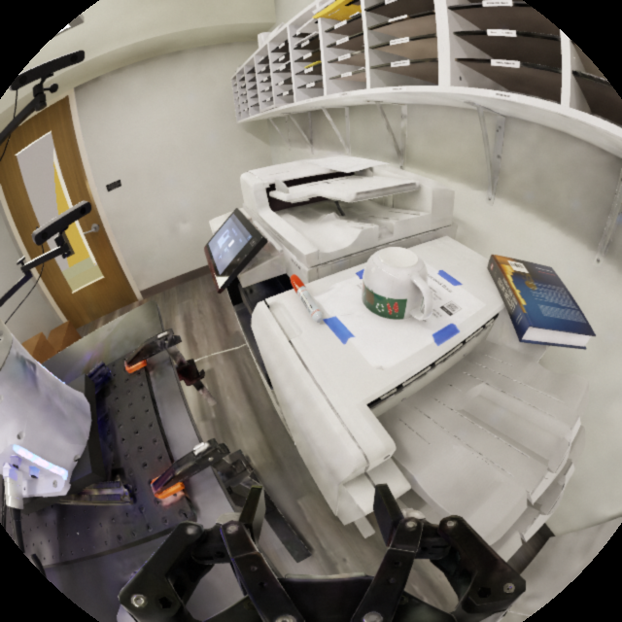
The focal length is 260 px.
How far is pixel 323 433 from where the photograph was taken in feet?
1.007

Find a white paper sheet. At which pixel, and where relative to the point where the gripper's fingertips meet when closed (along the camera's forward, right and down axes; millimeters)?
(380,351), offset (244, 100, -53)

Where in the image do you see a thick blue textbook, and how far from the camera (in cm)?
[517,285], 40.5 cm

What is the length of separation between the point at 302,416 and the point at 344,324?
0.166 meters

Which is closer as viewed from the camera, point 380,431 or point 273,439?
point 380,431

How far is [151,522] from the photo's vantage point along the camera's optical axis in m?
0.179

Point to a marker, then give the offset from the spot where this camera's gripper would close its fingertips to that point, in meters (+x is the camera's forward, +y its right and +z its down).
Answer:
[306, 298], offset (0.323, -0.013, -0.135)

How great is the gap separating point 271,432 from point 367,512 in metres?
1.115

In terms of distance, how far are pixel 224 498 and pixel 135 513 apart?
116 millimetres

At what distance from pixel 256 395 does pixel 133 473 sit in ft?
4.149

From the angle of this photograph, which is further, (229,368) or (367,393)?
(229,368)

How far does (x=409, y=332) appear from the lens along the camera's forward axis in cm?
40.1

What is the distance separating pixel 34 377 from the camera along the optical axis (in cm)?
15.9

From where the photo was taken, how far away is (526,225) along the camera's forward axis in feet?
1.780

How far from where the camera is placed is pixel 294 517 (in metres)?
0.915

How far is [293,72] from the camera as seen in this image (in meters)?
0.745

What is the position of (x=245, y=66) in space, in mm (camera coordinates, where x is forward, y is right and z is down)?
(1106, -424, -1579)

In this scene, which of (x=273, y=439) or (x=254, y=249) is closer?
(x=254, y=249)

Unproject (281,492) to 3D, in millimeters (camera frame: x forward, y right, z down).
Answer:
(1014, -140, 857)

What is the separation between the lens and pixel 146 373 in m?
0.342
